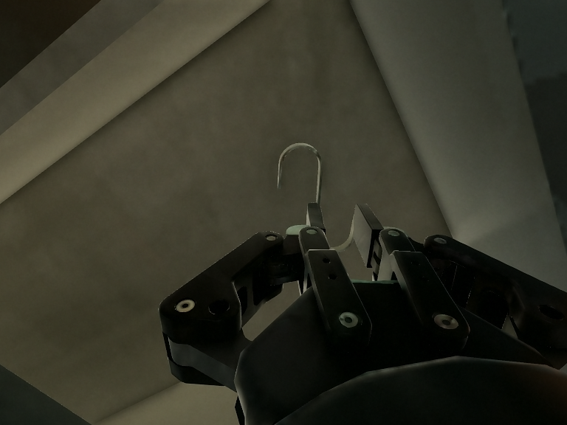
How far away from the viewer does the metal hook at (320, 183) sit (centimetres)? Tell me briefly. Looking through the camera, the metal hook at (320, 183) is about 15.9 cm away.
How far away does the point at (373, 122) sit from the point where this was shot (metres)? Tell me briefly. In this image, the depth of the point at (373, 122) is roughly 0.208 m.
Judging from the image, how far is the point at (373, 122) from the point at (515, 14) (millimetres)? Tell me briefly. Taking depth into account, the point at (373, 122) and the point at (515, 14) are 130 mm apart.
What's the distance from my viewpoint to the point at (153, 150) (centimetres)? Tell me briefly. Seen from the camera, the point at (153, 150) lies at a depth of 21.7 cm.
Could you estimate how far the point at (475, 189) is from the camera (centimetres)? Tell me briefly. Along the camera's viewing axis, the point at (475, 189) is 15.6 cm out.
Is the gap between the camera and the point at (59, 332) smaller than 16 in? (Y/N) Y.
